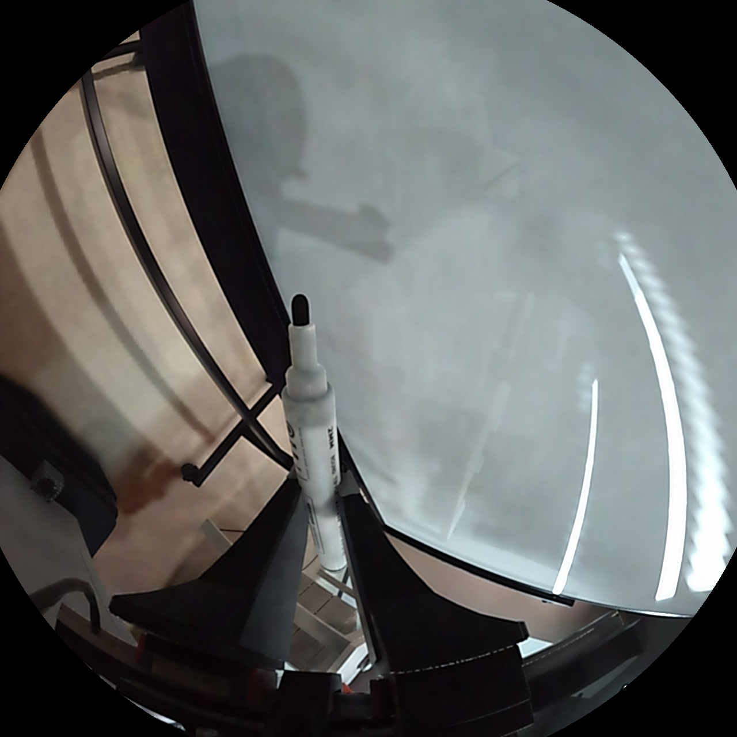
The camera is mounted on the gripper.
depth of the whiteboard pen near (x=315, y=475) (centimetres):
8.2
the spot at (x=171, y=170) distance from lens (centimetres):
50.0
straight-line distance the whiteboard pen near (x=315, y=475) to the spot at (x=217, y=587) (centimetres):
4.5
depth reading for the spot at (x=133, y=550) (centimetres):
59.5
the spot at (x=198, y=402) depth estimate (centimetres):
79.6
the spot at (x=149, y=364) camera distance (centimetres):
62.8
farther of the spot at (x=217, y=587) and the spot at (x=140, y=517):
spot at (x=140, y=517)
